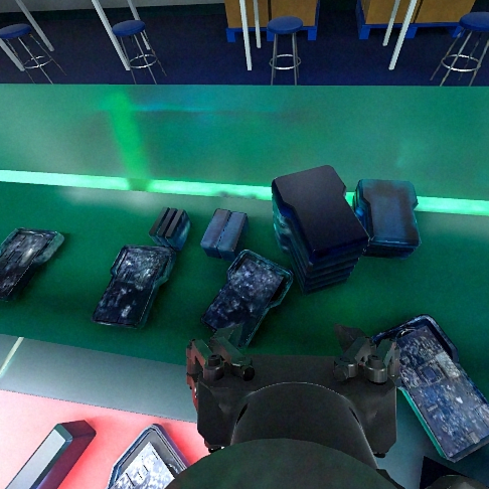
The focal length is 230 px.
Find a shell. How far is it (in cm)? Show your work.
Pixel: (332, 214)
Endpoints: (293, 225), (346, 200)
Size in pixels = √((346 - 293)² + (225 - 200)²) = 59 px
Actual size ≈ 8.0 cm
Distance = focal length × actual size / size in pixels = 230 × 8.0 / 59 = 31.2 cm
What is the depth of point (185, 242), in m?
0.470
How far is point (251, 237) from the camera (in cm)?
46.7
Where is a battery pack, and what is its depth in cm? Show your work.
Pixel: (217, 229)
Endpoints: (209, 256), (219, 208)
Size in pixels = √((219 - 209)² + (256 - 208)²) = 49 px
Actual size ≈ 9.3 cm
Distance = focal length × actual size / size in pixels = 230 × 9.3 / 49 = 43.7 cm
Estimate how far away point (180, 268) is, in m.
0.441
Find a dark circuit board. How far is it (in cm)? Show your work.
Pixel: (246, 297)
Endpoints: (225, 283), (267, 311)
Size in pixels = √((267 - 225)² + (311 - 283)²) = 50 px
Actual size ≈ 8.6 cm
Distance = focal length × actual size / size in pixels = 230 × 8.6 / 50 = 39.6 cm
